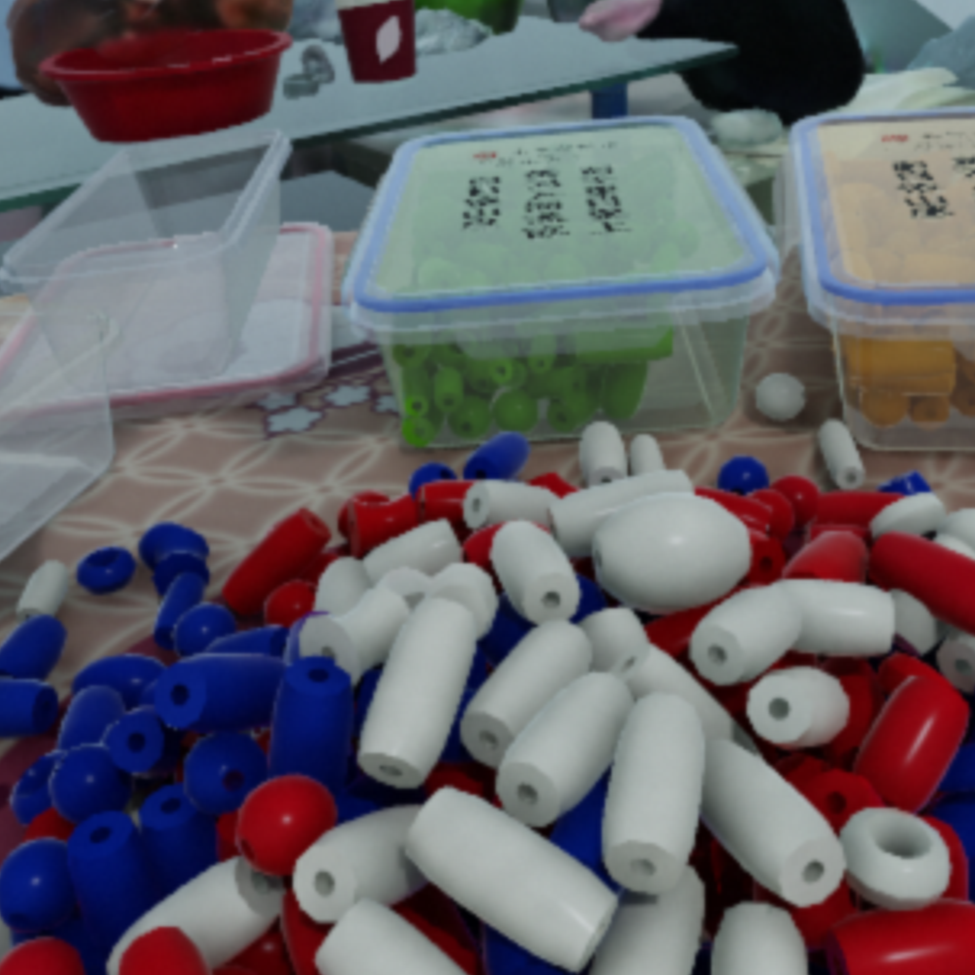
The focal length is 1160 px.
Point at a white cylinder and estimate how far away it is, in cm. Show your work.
Position in the image: (577, 744)
Edge pixels: (534, 719), (599, 778)
Size in the image = sqrt((599 - 534)**2 + (778 - 719)**2) = 88 px
Physical size ~ 1.4 cm
Depth = focal length * physical size / size in the image = 1160 * 1.4 / 88 = 18.5 cm
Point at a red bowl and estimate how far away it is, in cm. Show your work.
Position in the image: (217, 82)
Edge pixels: (71, 101), (279, 71)
Size in the image = sqrt((279 - 71)**2 + (101 - 71)**2) = 210 px
Physical size ~ 15.1 cm
Depth = focal length * physical size / size in the image = 1160 * 15.1 / 210 = 83.4 cm
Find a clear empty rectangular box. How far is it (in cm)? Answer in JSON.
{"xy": [178, 220], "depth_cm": 62.2}
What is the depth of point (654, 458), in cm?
36.8
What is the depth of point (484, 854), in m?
0.174
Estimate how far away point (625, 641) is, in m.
0.229
